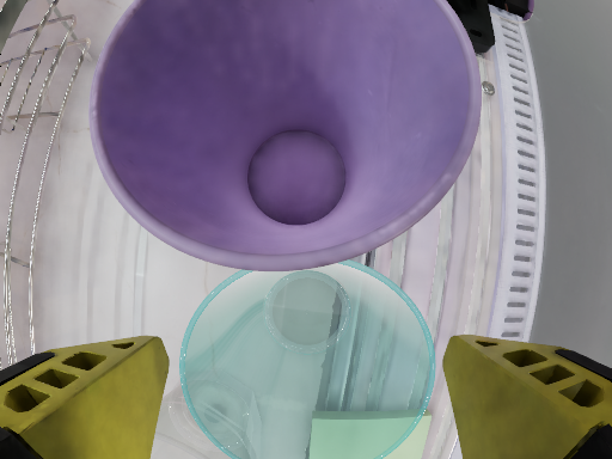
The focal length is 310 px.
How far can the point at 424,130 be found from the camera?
2.96 inches

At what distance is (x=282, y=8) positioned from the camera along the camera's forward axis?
0.08 meters

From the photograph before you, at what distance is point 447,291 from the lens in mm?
179

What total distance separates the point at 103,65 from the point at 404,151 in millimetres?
86

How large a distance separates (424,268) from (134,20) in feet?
0.61

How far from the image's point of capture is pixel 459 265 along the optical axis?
18.0 centimetres

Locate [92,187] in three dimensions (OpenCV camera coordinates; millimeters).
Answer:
(-153, -31, 183)

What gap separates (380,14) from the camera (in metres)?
0.07

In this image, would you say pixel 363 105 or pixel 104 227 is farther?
pixel 104 227

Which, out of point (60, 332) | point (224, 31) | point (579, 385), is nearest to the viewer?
point (579, 385)

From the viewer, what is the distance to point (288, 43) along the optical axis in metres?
0.10

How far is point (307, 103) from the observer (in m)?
0.15

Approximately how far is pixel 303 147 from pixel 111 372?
154 millimetres

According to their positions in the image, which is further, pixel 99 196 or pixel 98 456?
pixel 99 196

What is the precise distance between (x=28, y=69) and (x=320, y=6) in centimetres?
31.8

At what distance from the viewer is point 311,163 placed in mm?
179

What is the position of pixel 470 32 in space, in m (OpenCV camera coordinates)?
(0.121, -0.144, 0.170)
